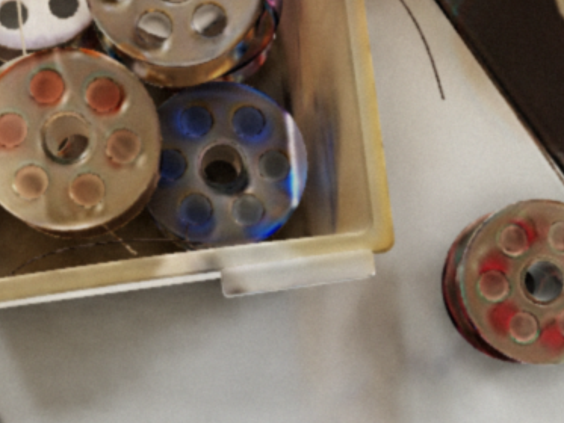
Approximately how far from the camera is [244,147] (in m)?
0.13

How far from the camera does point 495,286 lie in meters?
0.14

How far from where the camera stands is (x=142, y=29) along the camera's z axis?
0.12m

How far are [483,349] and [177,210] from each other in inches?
2.23

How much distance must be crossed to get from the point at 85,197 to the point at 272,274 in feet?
0.10

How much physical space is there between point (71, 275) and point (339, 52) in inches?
1.74

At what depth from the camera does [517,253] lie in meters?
0.14

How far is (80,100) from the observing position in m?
0.12

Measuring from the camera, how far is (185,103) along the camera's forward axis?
0.13 m

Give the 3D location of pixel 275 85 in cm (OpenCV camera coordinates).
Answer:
(-0.1, -2.1, 14.4)

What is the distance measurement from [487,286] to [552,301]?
10 millimetres

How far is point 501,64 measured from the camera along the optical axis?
0.15 metres

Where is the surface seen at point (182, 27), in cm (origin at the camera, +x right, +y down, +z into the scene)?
(-1.4, -2.6, 12.1)

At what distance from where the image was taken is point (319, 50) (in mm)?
121
